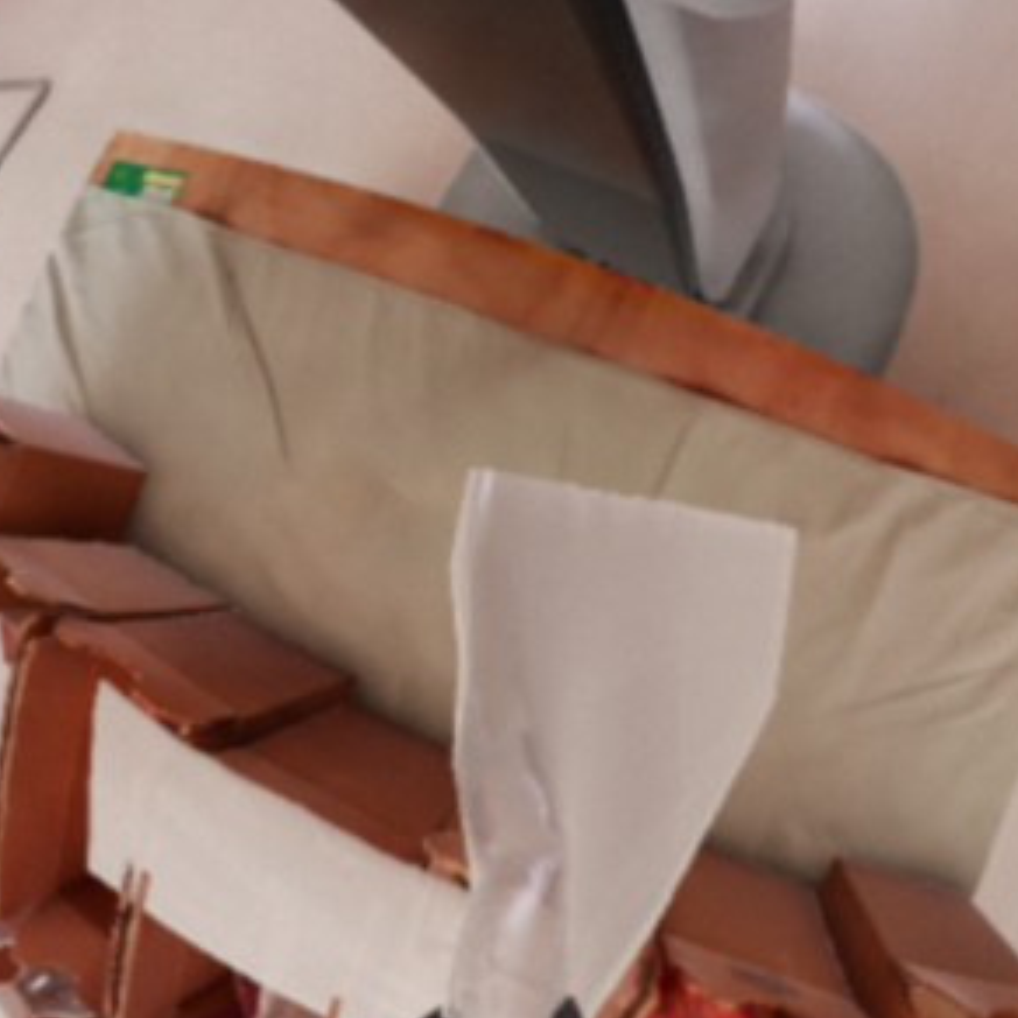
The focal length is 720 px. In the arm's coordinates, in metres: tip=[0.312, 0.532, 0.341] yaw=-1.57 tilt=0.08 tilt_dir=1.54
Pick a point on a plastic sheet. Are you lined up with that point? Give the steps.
Plastic sheet: at (204, 858)
Going straight down, the gripper lands at: (655, 647)
Error right in the picture ≈ -0.190 m
Error up in the picture ≈ -0.085 m
Picture right, in the arm's axes = (cos(yaw), sin(yaw)) = (cos(-1.57), sin(-1.57)) = (0.001, -1.000)
Picture up, in the arm's axes = (-sin(yaw), cos(yaw)) = (1.000, 0.001)
Move = error right × picture right + error up × picture up = -0.190 × (0.001, -1.000) + (-0.085) × (1.000, 0.001) = (-0.085, 0.190) m
New position = tip + move = (0.312, 0.532) + (-0.085, 0.190) = (0.227, 0.722) m
Distance to move = √((-0.085)² + 0.190²) = 0.208 m
Lined up (within 0.02 m)? 0.208 ≥ 0.02, so no
